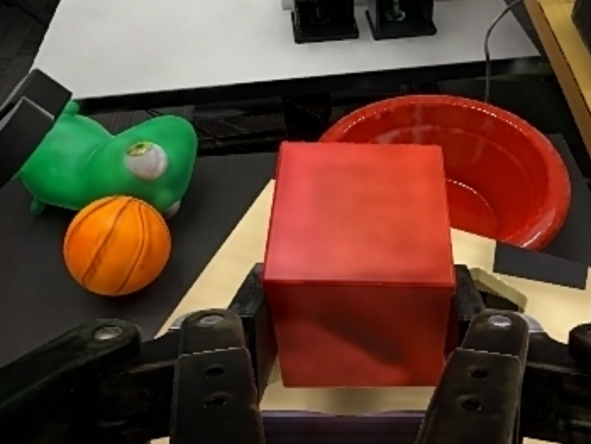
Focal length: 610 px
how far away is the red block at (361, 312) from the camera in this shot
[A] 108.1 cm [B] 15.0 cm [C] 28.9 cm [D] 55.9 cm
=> B
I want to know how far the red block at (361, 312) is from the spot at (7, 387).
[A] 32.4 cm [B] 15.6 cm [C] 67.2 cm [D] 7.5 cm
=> D
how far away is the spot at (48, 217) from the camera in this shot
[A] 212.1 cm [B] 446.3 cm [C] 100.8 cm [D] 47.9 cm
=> D
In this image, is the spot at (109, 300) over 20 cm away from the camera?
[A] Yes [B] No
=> A
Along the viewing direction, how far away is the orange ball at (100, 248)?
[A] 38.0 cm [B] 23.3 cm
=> A
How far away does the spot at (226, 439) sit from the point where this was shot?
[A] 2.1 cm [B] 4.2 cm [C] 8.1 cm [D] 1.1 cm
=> C
